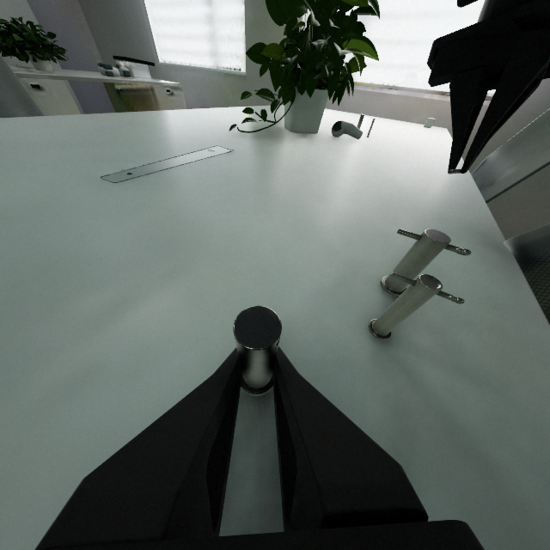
Relative to the fingertips, is the thick silver metal pin near (436, 244) or the table cable cover lid near (163, 165) nearer?
1: the thick silver metal pin
2: the table cable cover lid
1
